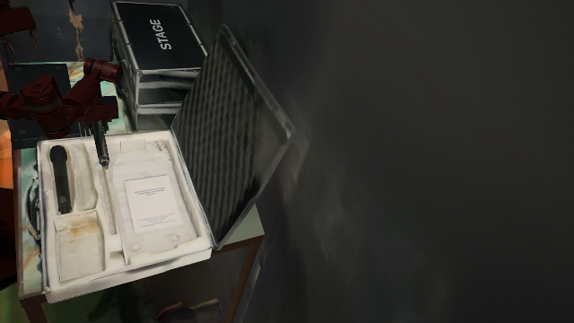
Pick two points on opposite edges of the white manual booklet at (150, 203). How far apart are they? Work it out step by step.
Physical size ≈ 15.9 cm
Edges: (130, 208), (176, 198)
Apparent size = √((176 - 130)² + (208 - 198)²) = 47 px
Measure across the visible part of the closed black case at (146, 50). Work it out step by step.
Physical size ≈ 38.5 cm
Edges: (114, 53), (208, 46)
Apparent size = √((208 - 114)² + (53 - 46)²) = 94 px
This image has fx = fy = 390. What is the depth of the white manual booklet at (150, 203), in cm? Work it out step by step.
Depth = focal length × physical size / apparent size = 390 × 15.9 / 47 = 131.9 cm
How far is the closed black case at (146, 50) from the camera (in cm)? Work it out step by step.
Depth = focal length × physical size / apparent size = 390 × 38.5 / 94 = 159.7 cm
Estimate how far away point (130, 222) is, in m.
1.309
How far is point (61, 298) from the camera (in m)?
1.077
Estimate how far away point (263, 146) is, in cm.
112.3
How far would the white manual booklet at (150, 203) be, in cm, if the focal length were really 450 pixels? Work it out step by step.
Depth = focal length × physical size / apparent size = 450 × 15.9 / 47 = 152.2 cm
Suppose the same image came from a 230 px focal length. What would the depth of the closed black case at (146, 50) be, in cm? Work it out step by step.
Depth = focal length × physical size / apparent size = 230 × 38.5 / 94 = 94.2 cm
